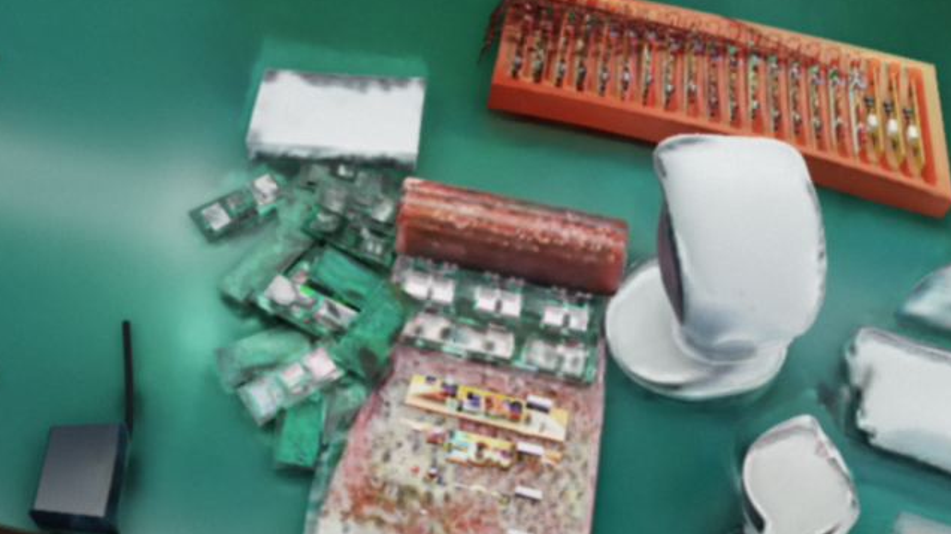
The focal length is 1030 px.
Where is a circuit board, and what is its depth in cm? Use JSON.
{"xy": [497, 413], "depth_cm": 64.9}
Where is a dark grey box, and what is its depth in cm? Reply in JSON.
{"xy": [99, 464], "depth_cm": 58.8}
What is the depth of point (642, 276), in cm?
71.6
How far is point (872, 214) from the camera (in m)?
0.803
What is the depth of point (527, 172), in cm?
79.2
